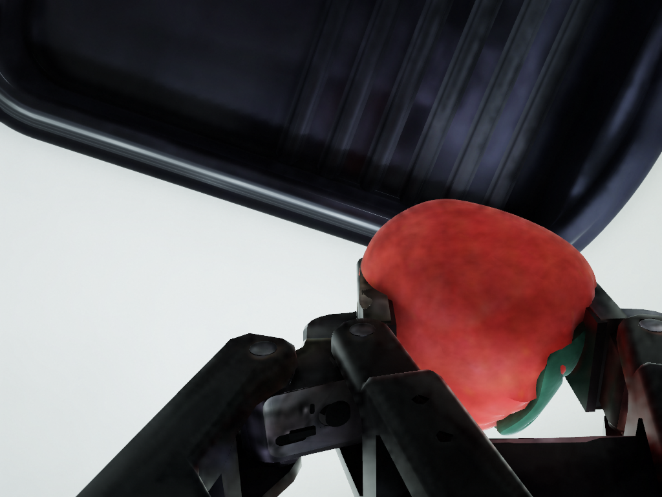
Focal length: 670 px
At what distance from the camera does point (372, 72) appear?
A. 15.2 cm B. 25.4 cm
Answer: B
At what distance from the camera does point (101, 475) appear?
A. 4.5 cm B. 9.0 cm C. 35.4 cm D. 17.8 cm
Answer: B
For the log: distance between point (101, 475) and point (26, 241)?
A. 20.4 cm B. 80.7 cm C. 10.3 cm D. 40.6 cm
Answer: A
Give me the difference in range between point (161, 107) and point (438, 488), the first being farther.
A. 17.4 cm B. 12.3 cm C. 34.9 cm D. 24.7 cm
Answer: A
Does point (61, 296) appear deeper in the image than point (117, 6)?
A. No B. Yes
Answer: B
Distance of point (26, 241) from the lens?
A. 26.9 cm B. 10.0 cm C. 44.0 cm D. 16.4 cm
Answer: A
